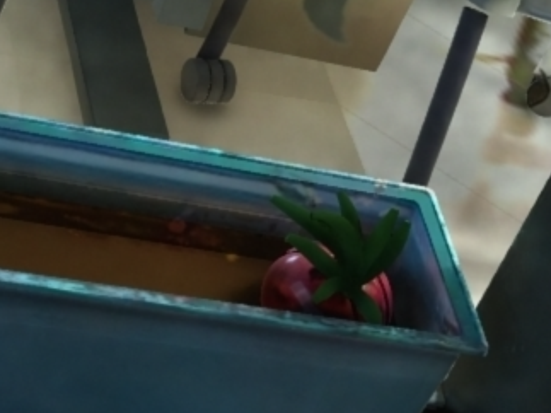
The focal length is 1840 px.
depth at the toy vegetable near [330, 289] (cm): 68.2
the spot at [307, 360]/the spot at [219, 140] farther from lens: spot at [219, 140]
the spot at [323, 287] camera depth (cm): 67.9
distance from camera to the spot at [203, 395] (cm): 69.1
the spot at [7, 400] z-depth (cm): 68.0
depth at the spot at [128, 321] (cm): 65.8
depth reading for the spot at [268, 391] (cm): 69.4
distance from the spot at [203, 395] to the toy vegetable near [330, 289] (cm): 6.2
